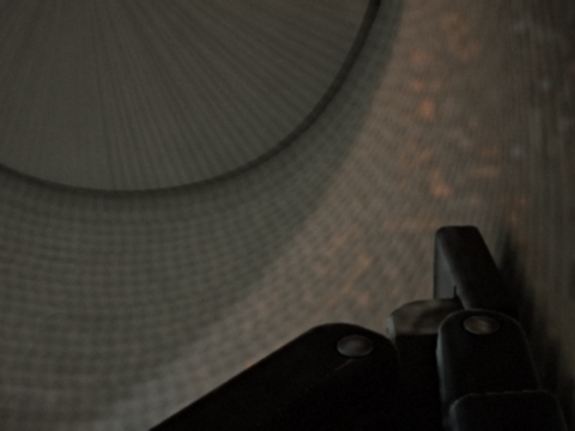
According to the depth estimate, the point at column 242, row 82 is eighteen inches from the camera.
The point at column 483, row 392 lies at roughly four inches from the camera.
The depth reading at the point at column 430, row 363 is five inches.
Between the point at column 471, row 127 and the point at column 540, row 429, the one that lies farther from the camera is the point at column 471, row 127.
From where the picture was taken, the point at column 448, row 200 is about ten inches away.
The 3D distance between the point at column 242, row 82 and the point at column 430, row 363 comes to fourteen inches.
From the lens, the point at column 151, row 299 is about sixteen inches away.
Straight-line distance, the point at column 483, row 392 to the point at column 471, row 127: five inches.
